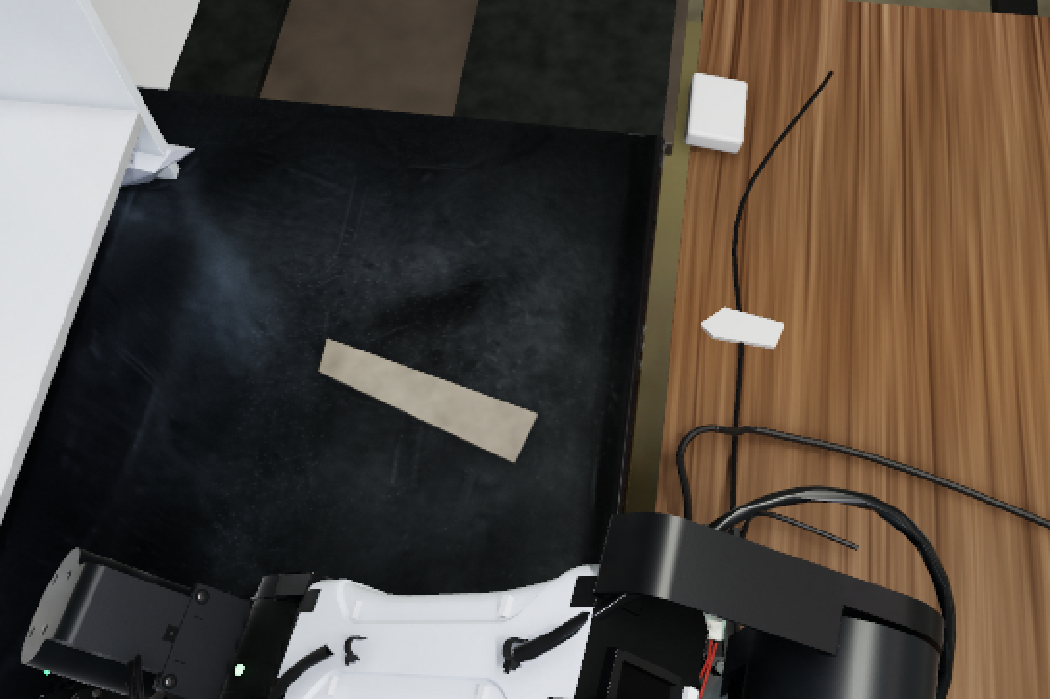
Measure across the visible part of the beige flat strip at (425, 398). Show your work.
Real size ~ 17.3 cm
Edge pixels: (322, 357), (525, 438)
Apparent size = sqrt((525 - 322)**2 + (438 - 357)**2) = 219 px
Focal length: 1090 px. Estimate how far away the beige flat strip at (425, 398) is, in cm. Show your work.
Depth = focal length * real size / apparent size = 1090 * 17.3 / 219 = 86.1 cm
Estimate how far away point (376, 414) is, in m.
0.833
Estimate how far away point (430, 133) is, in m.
0.951
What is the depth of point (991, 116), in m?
0.990
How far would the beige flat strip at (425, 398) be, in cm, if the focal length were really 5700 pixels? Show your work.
Depth = focal length * real size / apparent size = 5700 * 17.3 / 219 = 450.3 cm
